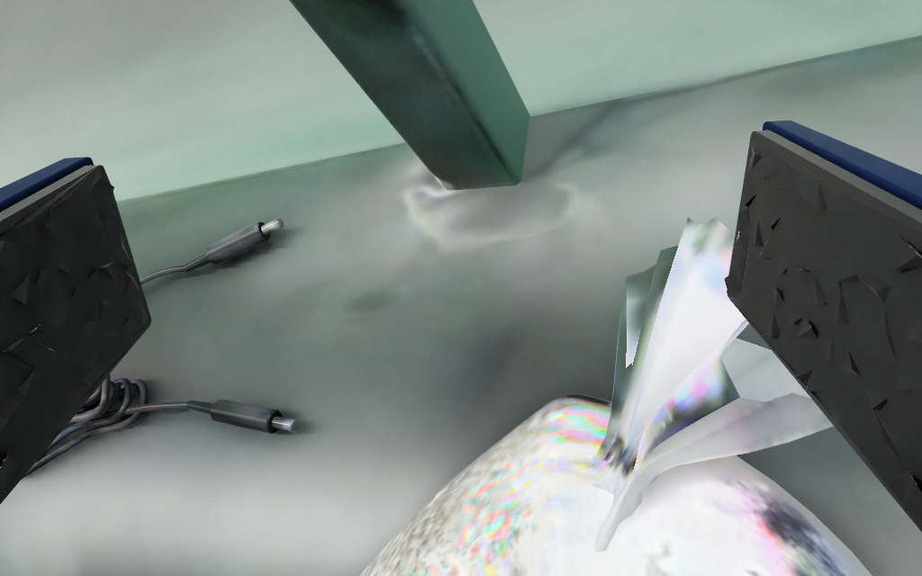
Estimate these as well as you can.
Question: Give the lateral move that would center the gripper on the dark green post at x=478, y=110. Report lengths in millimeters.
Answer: 13 millimeters to the right to line up with the dark green post at x=478, y=110.

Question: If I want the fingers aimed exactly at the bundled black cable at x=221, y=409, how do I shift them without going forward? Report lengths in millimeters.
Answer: Correction is 106 millimeters to the left and 152 millimeters down.

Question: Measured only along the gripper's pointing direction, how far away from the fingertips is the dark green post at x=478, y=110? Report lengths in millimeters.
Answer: 169 millimeters along the approach axis.

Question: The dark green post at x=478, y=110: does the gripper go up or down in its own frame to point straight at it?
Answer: In the gripper frame, pointing straight at the dark green post at x=478, y=110 requires the gripper to move down.

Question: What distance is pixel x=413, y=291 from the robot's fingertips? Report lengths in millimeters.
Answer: The gap is 207 millimeters.

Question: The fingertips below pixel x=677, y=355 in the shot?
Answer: No.

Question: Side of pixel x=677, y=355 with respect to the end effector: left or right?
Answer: Looks like right.

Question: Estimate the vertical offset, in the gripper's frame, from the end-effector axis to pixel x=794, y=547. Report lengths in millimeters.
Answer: A correction of 96 millimeters down.

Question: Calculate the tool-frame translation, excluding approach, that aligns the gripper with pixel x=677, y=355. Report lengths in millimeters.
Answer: Aligning the claw with pixel x=677, y=355 in the gripper frame takes 61 millimeters to the right and 56 millimeters down.

